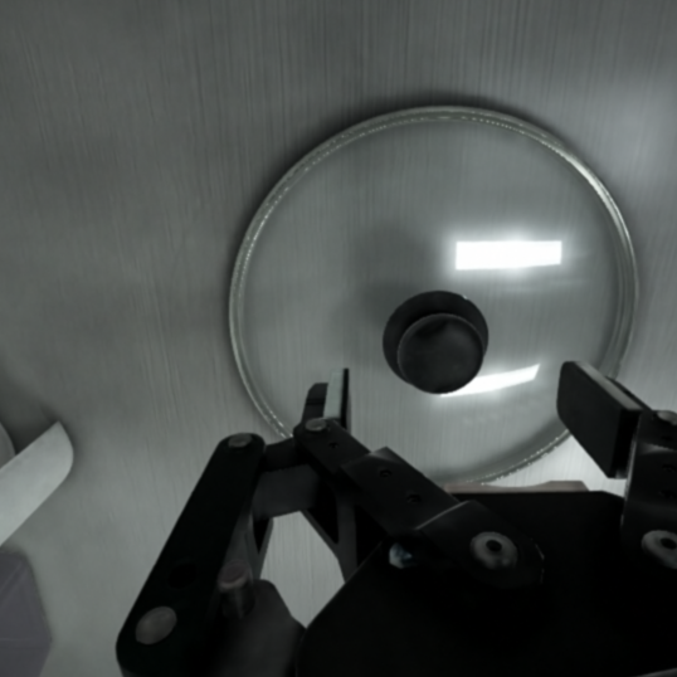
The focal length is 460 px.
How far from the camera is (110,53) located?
0.799ft

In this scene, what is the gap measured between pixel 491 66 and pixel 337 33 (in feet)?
0.266

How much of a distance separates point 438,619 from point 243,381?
0.842ft

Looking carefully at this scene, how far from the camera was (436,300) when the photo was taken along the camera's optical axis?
24.9 cm

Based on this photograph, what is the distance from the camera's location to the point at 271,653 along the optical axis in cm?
6.9

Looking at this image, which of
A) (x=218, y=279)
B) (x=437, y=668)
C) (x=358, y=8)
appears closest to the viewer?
(x=437, y=668)

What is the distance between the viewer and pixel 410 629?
0.217 feet

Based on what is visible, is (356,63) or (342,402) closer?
(342,402)

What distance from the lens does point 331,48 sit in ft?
0.781

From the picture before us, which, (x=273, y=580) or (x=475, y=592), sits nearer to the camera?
(x=475, y=592)

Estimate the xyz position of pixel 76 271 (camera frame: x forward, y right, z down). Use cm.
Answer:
(28.8, -16.1, -4.2)

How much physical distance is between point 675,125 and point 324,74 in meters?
0.190

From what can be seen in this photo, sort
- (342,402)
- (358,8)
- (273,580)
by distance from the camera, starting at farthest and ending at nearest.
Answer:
1. (273,580)
2. (358,8)
3. (342,402)

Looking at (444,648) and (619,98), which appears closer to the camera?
(444,648)

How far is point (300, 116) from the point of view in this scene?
0.250 metres

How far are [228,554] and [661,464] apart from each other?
8.4cm

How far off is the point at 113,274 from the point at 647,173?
1.041 feet

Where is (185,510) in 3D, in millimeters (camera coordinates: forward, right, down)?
(91, -30, 34)

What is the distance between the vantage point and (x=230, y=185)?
265 mm

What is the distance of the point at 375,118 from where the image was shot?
0.239m

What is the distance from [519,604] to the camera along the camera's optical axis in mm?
63

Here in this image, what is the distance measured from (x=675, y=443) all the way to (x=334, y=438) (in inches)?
3.08

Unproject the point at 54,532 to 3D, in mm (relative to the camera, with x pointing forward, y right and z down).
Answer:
(367, -223, 153)
